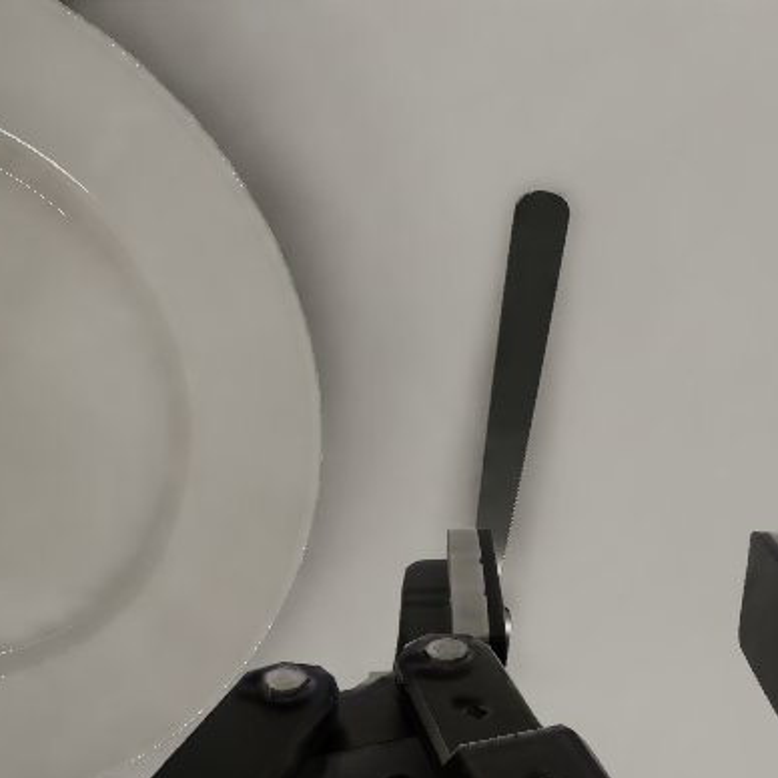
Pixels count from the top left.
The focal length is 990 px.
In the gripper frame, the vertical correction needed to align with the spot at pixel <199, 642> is 7.6cm down.
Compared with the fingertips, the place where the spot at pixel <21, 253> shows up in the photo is higher.
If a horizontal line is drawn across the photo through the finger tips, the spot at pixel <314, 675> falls below it.
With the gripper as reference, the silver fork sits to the left.
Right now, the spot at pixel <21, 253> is 19.6cm from the gripper tips.
